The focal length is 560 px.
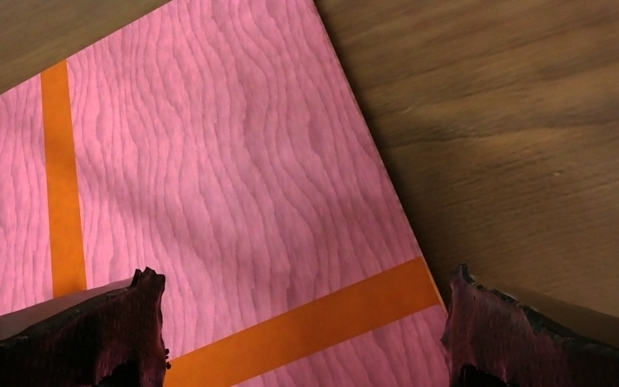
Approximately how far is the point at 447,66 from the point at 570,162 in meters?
0.06

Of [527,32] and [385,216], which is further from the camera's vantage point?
[527,32]

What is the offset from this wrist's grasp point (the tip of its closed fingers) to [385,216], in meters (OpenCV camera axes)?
(0.023, -0.012, 0.076)

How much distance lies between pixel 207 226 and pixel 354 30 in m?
0.10

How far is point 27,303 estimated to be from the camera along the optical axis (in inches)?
7.71

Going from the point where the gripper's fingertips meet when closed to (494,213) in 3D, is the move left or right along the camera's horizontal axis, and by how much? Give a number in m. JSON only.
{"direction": "right", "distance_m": 0.058}

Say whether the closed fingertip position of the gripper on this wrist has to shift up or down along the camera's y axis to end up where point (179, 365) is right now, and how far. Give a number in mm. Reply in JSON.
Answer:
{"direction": "down", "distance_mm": 33}

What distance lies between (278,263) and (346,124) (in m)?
0.05

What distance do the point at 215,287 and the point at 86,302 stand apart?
115mm

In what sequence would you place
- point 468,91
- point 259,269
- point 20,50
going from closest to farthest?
1. point 259,269
2. point 468,91
3. point 20,50

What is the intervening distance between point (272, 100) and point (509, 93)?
80mm

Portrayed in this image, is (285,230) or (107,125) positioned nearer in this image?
(285,230)

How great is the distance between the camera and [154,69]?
0.22 meters

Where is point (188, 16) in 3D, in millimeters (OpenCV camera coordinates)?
(-49, -72, 227)

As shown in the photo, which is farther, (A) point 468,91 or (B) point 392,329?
(A) point 468,91

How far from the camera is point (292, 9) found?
0.682 ft

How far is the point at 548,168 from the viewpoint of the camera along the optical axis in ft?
0.56

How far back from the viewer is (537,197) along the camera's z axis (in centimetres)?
16.9

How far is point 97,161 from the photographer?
0.21m

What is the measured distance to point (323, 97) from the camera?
186 mm

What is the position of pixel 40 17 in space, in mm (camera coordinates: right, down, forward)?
(-145, -95, 300)

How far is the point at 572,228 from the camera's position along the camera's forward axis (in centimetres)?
16.2

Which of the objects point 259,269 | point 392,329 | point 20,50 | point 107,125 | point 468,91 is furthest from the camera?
point 20,50

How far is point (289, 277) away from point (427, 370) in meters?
0.05

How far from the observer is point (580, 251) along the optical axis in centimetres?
15.9

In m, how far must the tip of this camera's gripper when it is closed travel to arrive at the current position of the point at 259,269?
0.09

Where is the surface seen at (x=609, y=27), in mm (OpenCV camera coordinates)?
(99, -55, 183)
